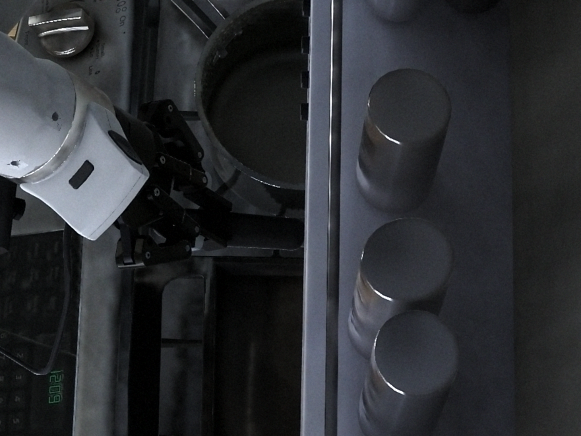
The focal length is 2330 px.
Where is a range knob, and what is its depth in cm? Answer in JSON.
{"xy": [68, 35], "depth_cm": 202.7}
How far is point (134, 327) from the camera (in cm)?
188.9
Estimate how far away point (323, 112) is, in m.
1.17
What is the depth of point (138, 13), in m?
2.05
